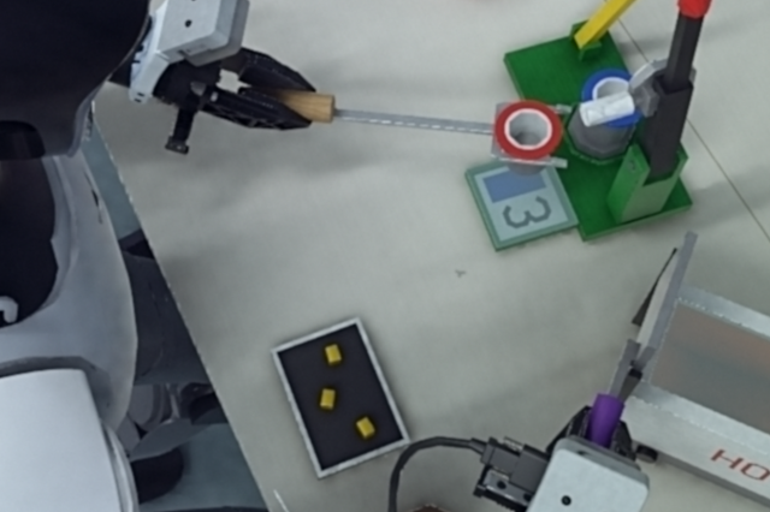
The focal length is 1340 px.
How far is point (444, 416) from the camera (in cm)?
89.3
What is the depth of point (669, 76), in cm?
81.8
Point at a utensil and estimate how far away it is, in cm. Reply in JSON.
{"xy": [303, 101], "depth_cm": 91.1}
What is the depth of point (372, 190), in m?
0.969
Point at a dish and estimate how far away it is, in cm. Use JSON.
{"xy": [339, 424], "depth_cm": 88.3}
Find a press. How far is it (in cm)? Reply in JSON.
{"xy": [523, 216], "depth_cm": 95.1}
